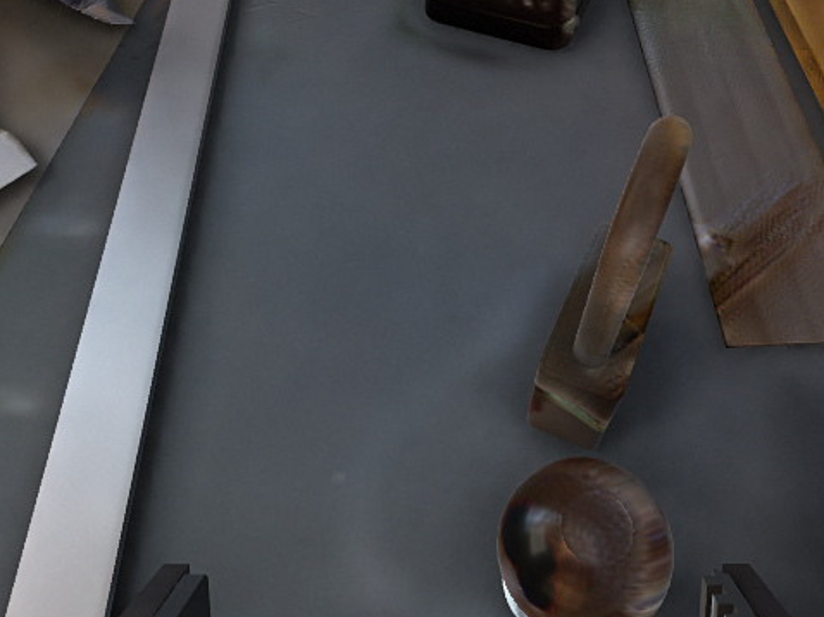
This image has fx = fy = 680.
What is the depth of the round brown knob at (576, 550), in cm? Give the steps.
True size: about 3.5 cm
Edge pixels: (498, 550), (673, 550)
Apparent size = 673 - 498 = 175 px
Depth = focal length * true size / apparent size = 680 * 3.5 / 175 = 13.6 cm
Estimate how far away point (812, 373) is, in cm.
21.1
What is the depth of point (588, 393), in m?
0.167
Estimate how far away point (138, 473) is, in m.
0.193
